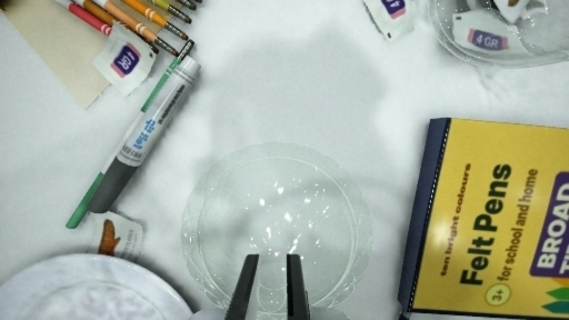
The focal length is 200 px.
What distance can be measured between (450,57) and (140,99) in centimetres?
24.9

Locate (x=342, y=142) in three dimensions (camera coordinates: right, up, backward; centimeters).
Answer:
(4.8, 1.4, -16.2)

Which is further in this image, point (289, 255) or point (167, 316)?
point (167, 316)

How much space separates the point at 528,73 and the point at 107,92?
0.34 meters

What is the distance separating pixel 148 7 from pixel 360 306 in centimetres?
29.6

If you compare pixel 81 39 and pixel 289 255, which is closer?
pixel 289 255

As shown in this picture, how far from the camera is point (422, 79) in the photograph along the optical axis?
0.16 meters

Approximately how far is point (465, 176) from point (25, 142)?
34.4 cm

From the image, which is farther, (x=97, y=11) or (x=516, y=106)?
(x=516, y=106)

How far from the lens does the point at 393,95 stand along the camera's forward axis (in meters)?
0.16

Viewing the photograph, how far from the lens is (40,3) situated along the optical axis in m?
0.15

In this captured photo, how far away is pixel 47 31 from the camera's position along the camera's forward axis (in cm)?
14.9

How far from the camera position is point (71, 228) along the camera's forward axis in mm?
158

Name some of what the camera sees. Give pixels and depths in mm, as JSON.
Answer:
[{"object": "printed packet", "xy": [127, 49], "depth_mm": 146}, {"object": "coloring utensil", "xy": [172, 9], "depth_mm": 143}]

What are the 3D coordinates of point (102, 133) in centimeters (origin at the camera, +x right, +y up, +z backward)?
(-14.6, 2.1, -15.8)

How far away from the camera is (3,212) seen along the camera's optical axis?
163mm

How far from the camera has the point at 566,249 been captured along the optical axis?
0.511 feet

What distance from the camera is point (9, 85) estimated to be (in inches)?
6.04
